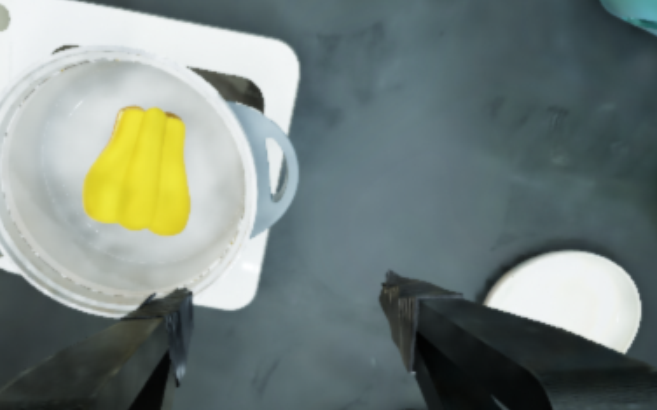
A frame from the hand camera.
The point at (173, 259) has a depth from the camera of 228 millimetres.
Between the point at (231, 18) and the point at (610, 360), the lens is nearest to the point at (610, 360).
Between the point at (95, 351) and the point at (614, 114), the lens is nearest to the point at (95, 351).
Measured from the camera, the point at (25, 184) is 186 millimetres away.
In this image, the depth of the point at (63, 355) is roughly 84 millimetres.
